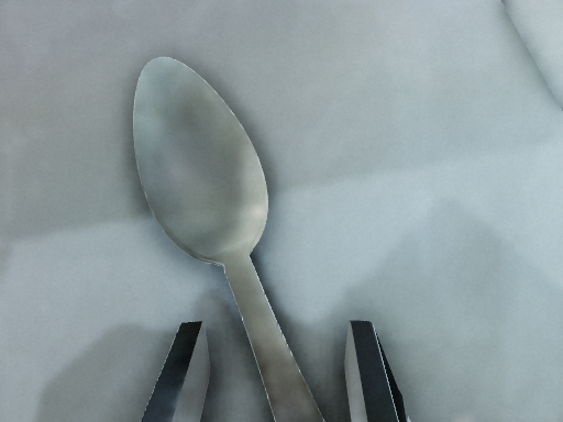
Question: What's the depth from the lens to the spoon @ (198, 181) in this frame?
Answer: roughly 4.9 inches

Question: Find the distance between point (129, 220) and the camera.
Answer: roughly 4.8 inches

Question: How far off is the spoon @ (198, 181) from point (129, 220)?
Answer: roughly 1.0 inches

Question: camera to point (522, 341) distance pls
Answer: roughly 4.3 inches

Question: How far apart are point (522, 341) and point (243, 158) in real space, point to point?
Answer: roughly 4.0 inches

